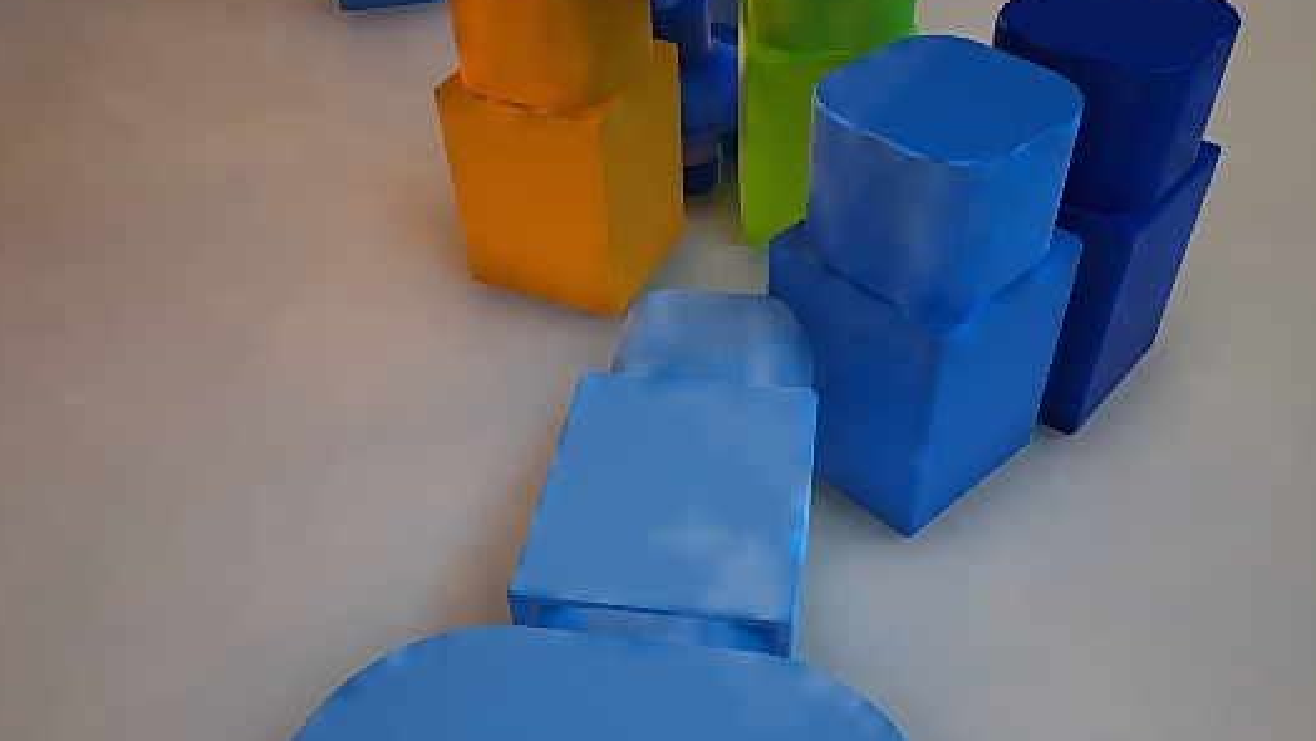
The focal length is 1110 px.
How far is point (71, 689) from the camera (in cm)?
14.9
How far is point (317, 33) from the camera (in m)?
0.283
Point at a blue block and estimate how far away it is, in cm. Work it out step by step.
Location: (948, 362)
Edges: (855, 502), (981, 42)
Size in the image = √((981 - 855)² + (502 - 42)²) = 477 px
True size ≈ 6.4 cm
Distance from the camera = focal length × true size / size in the image = 1110 × 6.4 / 477 = 14.9 cm
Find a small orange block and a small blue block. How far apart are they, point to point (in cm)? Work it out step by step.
Small orange block: at (558, 189), depth ≈ 18.5 cm
Small blue block: at (656, 486), depth ≈ 12.9 cm
Difference across the image ≈ 5.5 cm
Depth difference = 18.5 - 12.9 = 5.6 cm
Straight-line distance = √(difference across the image² + depth difference²) = √(5.5² + 5.6²) = 7.8 cm
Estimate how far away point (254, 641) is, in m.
0.154
